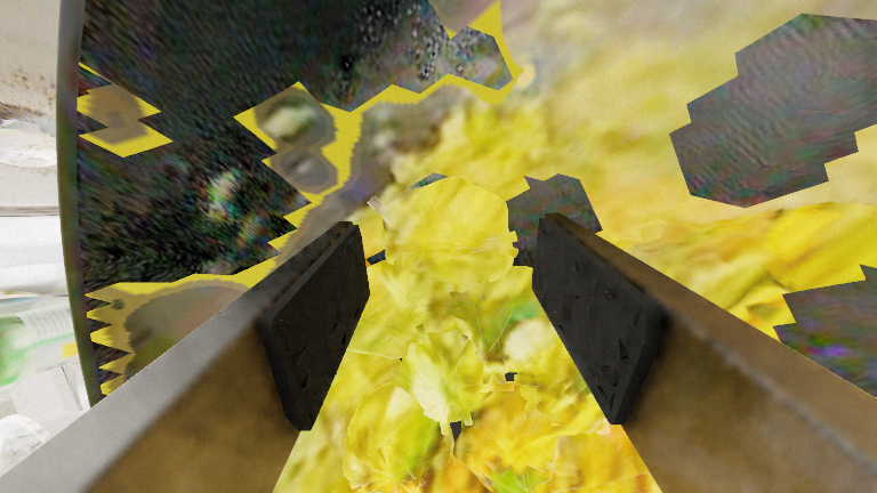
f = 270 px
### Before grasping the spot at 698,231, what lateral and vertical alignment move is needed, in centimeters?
8.7cm right and 0.3cm up in the tool frame.

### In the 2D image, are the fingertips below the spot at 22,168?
Yes.

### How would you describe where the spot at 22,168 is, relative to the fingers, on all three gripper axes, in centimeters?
About 36.6cm left, 0.6cm up and 16.5cm forward.

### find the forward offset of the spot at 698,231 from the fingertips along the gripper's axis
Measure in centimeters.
1.6cm along the approach axis.

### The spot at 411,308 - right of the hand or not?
no

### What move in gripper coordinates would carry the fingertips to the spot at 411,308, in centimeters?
It's 1.5cm left, 3.2cm down and 1.9cm forward in the gripper's frame.

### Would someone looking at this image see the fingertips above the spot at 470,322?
Yes.

